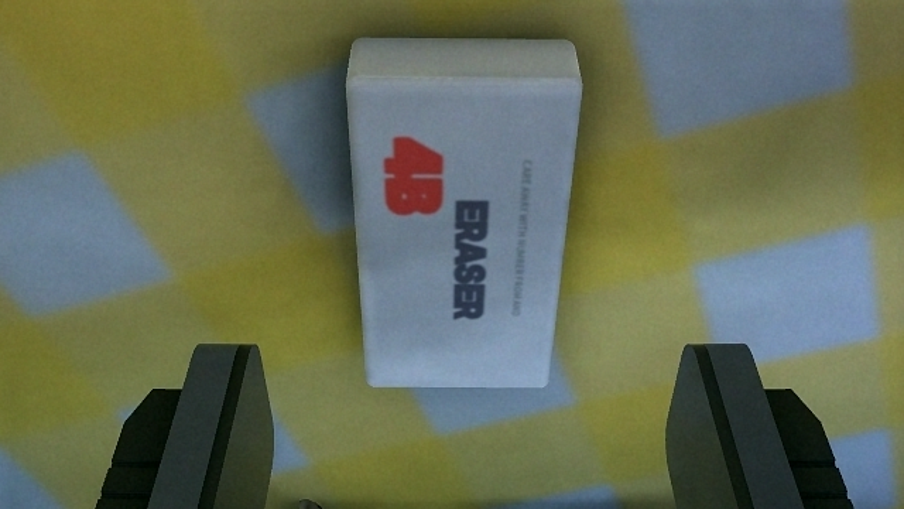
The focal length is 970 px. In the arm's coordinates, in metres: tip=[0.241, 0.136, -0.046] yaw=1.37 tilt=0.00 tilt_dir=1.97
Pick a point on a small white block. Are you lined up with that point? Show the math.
Small white block: pixel (504, 163)
Spot straight below the gripper: (467, 257)
Offset right in the picture ≈ 0.005 m
Offset up in the picture ≈ 0.016 m
Picture right, in the arm's axes = (cos(yaw), sin(yaw)) = (cos(1.37), sin(1.37)) = (0.199, 0.980)
Picture up, in the arm's axes = (-sin(yaw), cos(yaw)) = (-0.980, 0.199)
Move = offset right × picture right + offset up × picture up = 0.005 × (0.199, 0.980) + 0.016 × (-0.980, 0.199) = (-0.015, 0.008) m
New position = tip + move = (0.241, 0.136) + (-0.015, 0.008) = (0.226, 0.144) m
Length of the move = √((-0.015)² + 0.008²) = 0.017 m
Lined up (within 0.02 m)? 0.017 < 0.02, so yes
